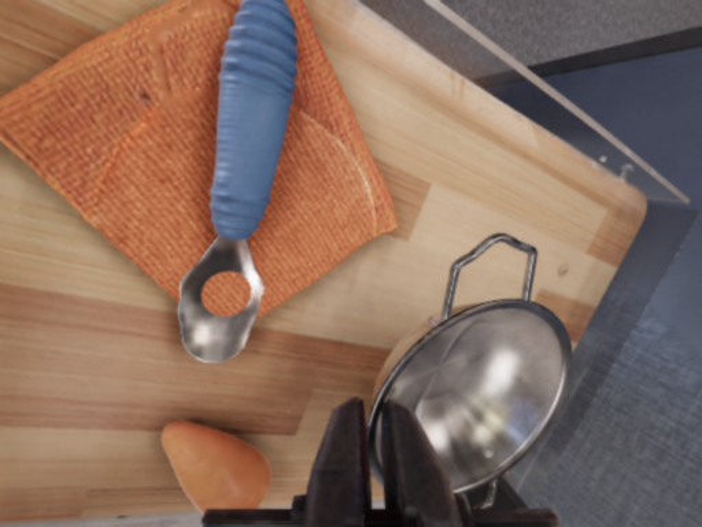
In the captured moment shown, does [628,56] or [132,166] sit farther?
[628,56]

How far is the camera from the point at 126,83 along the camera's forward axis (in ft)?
0.351

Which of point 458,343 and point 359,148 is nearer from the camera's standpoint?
point 359,148

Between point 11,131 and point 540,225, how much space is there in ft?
0.775

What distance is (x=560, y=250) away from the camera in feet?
0.713

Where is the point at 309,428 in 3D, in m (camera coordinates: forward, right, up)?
(0.190, -0.023, -0.091)

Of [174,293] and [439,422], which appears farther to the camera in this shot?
[439,422]

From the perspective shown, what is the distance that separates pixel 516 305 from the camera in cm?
12.6

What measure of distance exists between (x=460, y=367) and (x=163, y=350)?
135mm

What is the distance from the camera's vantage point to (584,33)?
88.0 cm

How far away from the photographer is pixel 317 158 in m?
0.136

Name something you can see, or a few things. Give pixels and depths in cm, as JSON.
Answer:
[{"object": "silver wok style pan", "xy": [451, 368], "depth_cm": 16.6}, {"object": "spoon", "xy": [252, 133], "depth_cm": 11.1}, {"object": "orange carrot", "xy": [203, 464], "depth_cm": 14.7}]

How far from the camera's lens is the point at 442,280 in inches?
7.51

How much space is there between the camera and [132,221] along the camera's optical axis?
120 millimetres

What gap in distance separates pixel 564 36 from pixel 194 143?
3.545 ft

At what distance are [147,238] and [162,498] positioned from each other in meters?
0.136

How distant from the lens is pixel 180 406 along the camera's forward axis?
159mm

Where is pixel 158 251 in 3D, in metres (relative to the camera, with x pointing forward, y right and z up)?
(0.127, -0.071, 0.004)
